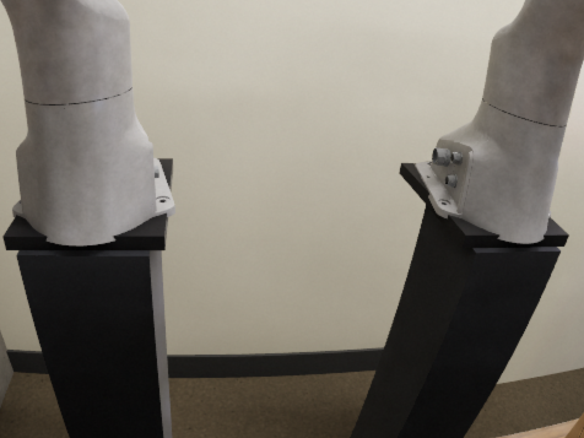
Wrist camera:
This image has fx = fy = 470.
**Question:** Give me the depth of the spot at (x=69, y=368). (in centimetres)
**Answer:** ~50.4 cm.

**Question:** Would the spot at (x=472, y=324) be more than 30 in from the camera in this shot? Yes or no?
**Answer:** No.

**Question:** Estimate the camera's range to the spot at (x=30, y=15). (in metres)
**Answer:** ~0.327 m.

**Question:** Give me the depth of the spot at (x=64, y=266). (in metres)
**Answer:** ~0.433 m.

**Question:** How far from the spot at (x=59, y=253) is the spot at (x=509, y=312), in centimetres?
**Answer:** ~55.4 cm.

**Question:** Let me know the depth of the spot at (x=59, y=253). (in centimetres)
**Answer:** ~43.0 cm.

